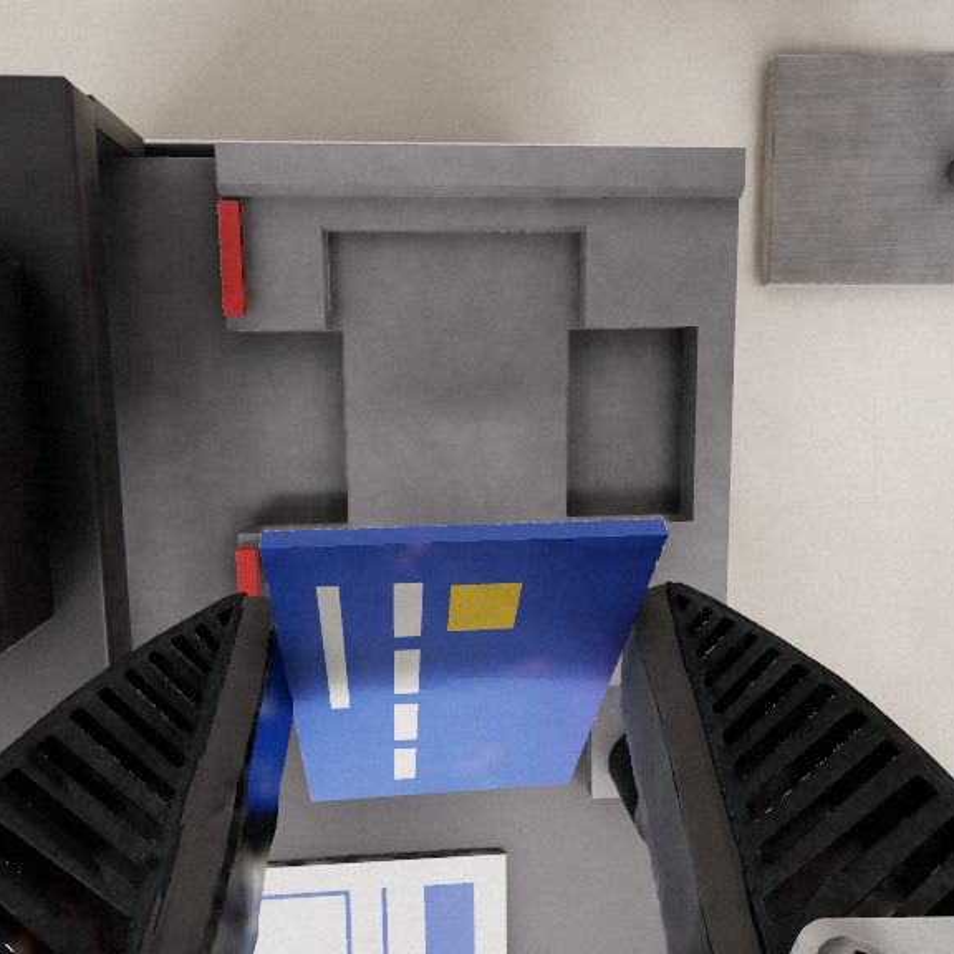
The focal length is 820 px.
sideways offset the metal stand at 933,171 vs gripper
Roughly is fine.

right: 0.19 meters

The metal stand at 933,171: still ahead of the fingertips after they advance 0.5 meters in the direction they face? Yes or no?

no

